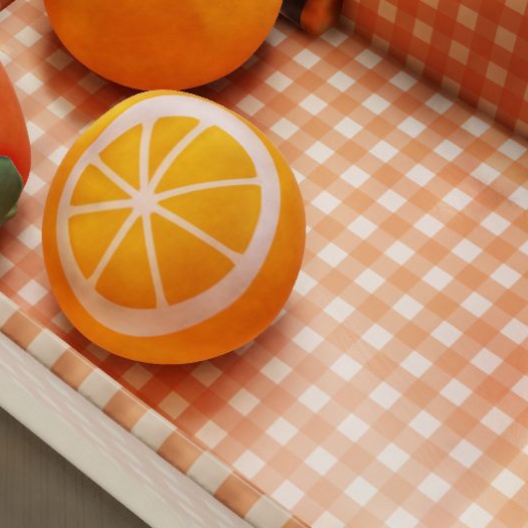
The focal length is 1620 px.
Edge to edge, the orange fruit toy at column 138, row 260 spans 2.1 inches.
